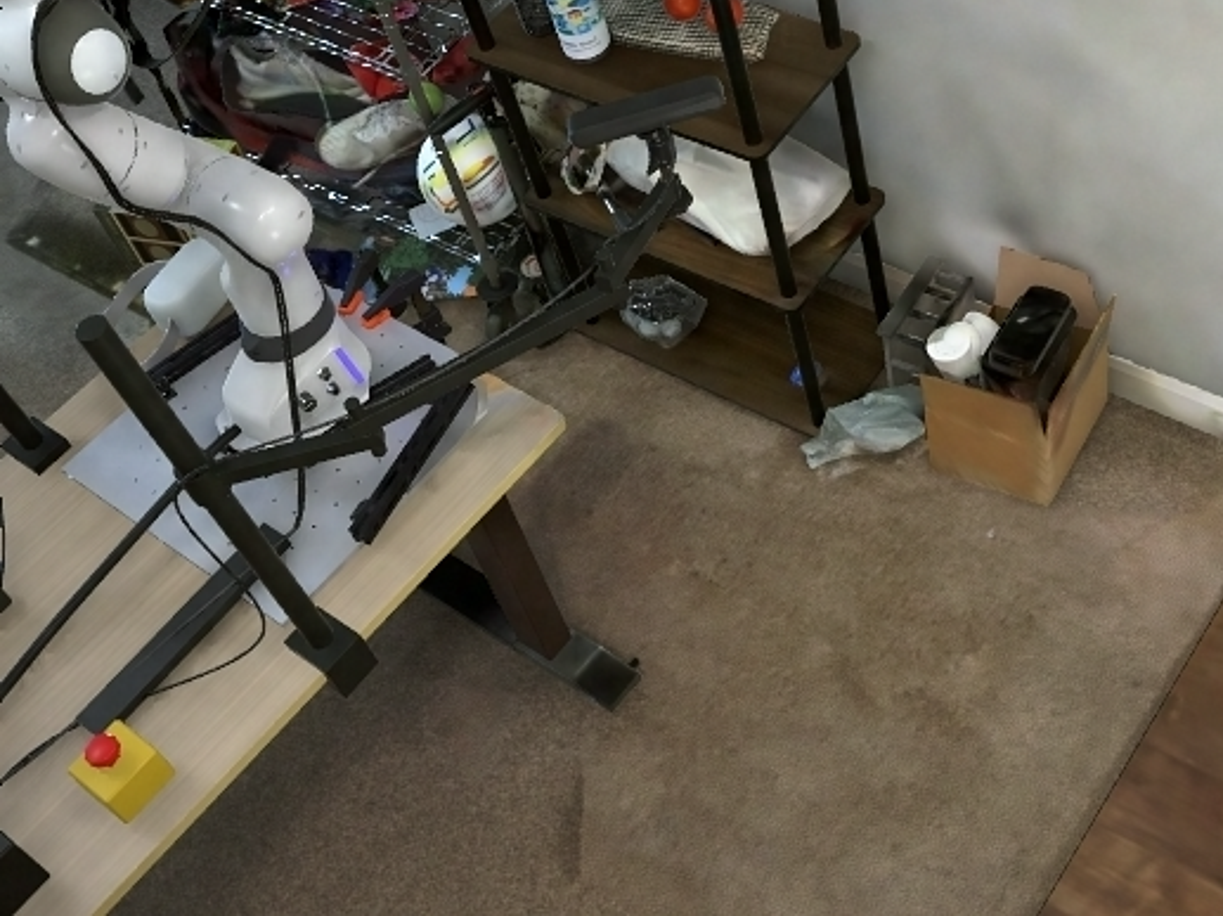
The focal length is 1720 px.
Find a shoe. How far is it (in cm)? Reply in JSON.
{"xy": [367, 150], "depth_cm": 334.5}
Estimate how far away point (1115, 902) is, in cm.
248.2
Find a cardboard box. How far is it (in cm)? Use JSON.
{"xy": [1006, 439], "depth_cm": 284.1}
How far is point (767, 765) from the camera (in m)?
2.689
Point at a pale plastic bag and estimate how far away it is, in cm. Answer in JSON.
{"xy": [869, 415], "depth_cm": 302.5}
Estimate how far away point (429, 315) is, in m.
2.511
